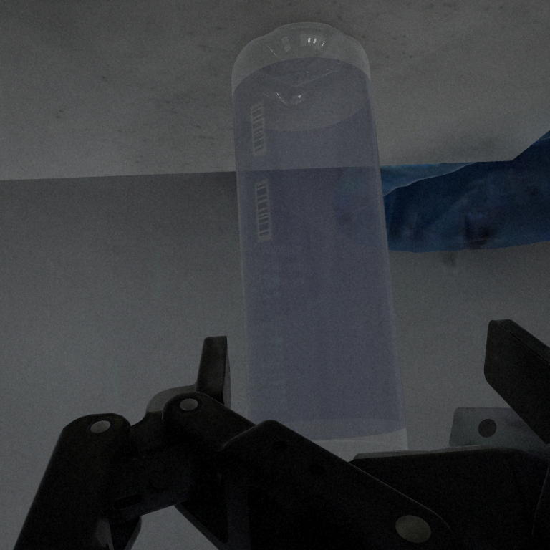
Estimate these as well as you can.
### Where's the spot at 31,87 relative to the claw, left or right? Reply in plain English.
Confirmed: left.

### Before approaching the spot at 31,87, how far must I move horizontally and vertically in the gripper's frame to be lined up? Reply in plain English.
Go 15.3 cm left and 8.7 cm up.

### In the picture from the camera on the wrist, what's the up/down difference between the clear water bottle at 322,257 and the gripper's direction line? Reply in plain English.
Go 1.6 cm up.

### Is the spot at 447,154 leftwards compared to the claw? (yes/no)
No

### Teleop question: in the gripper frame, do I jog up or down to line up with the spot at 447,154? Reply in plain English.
It's up in the gripper's frame.

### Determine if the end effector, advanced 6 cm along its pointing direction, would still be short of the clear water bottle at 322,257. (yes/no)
No

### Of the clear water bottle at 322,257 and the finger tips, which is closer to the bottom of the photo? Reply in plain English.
The finger tips are closer to the bottom edge than the clear water bottle at 322,257.

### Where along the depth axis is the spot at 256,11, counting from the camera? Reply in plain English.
Roughly 23.1 cm from the viewpoint.

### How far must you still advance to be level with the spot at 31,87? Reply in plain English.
Looks like 15.0 cm.

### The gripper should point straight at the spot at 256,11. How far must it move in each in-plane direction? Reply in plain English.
About 2.8 cm left and 11.8 cm up.

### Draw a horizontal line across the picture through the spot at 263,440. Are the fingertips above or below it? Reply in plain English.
The fingertips appear above the spot at 263,440 in the picture.

